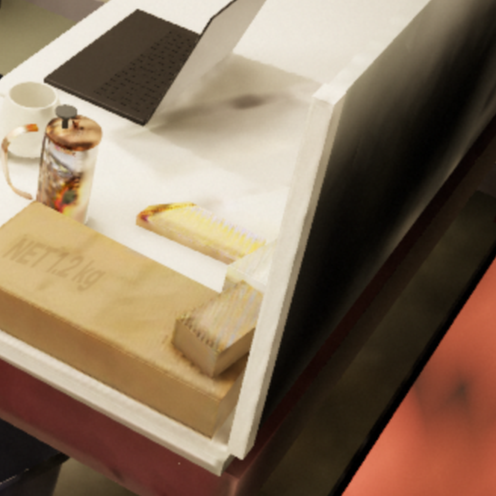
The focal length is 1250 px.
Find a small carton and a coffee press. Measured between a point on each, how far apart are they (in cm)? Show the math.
Small carton: pixel (233, 328), depth ≈ 167.0 cm
Coffee press: pixel (79, 126), depth ≈ 189.2 cm
Gap across the image ≈ 37.2 cm
Depth gap = 189.2 - 167.0 = 22.2 cm
Distance = √(gap across the image² + depth gap²) = √(37.2² + 22.2²) = 43.3 cm
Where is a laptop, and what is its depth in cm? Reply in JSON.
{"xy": [142, 55], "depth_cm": 235.0}
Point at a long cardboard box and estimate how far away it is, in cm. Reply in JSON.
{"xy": [68, 315], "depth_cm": 172.5}
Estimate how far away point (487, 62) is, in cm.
199.6
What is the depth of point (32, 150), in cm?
208.1
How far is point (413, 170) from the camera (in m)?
1.85
